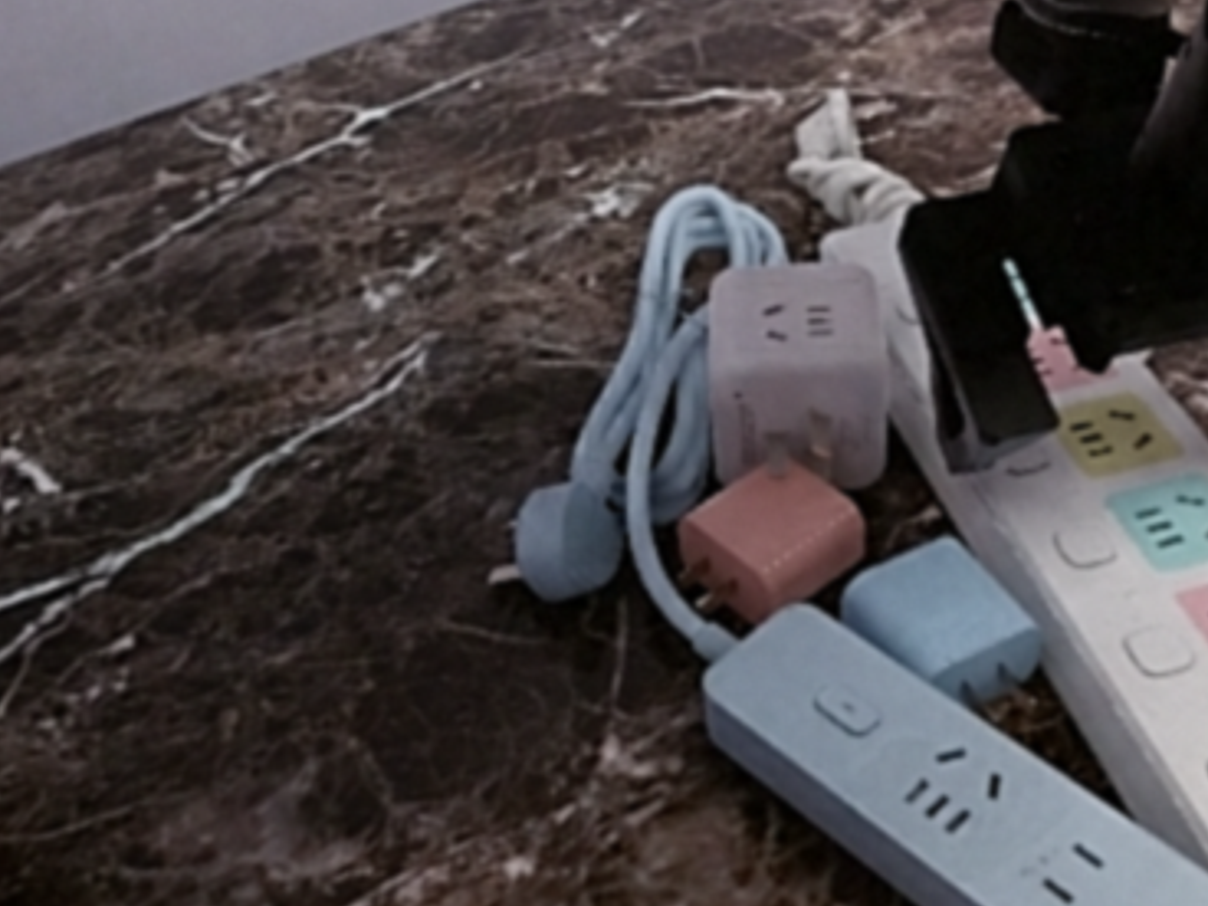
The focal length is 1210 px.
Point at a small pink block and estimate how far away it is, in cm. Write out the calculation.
Position in the image: (773, 530)
Opposite edges: (705, 584), (843, 492)
Apparent span = sqrt((843 - 705)^2 + (584 - 492)^2) = 166 px
Actual span ≈ 5.2 cm
Distance from the camera = focal length * actual span / apparent span = 1210 * 5.2 / 166 = 37.9 cm
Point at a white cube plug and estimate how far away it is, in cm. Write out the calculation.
Position in the image: (792, 356)
Opposite edges: (709, 375), (889, 375)
Apparent span = 889 - 709 = 180 px
Actual span ≈ 5.6 cm
Distance from the camera = focal length * actual span / apparent span = 1210 * 5.6 / 180 = 37.6 cm
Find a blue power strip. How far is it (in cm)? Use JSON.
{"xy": [1052, 864], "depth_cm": 29.0}
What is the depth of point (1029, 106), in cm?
59.5
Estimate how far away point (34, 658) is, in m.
0.39
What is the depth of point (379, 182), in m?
0.58
